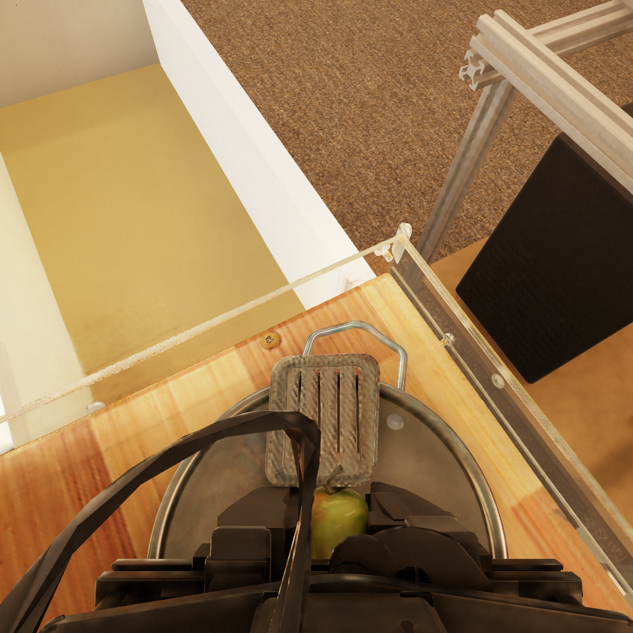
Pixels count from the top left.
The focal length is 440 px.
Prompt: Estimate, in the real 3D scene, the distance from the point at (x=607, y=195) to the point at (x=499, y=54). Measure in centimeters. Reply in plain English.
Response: The straight-line distance between the point at (x=607, y=195) and the point at (x=499, y=54) is 14.9 cm.

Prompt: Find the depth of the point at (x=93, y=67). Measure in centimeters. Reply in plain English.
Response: From the lens, the point at (x=93, y=67) is about 36.8 cm away.

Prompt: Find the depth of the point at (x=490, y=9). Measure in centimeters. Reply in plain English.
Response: Along the camera's viewing axis, the point at (x=490, y=9) is 122.3 cm out.

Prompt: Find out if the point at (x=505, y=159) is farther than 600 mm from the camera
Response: yes

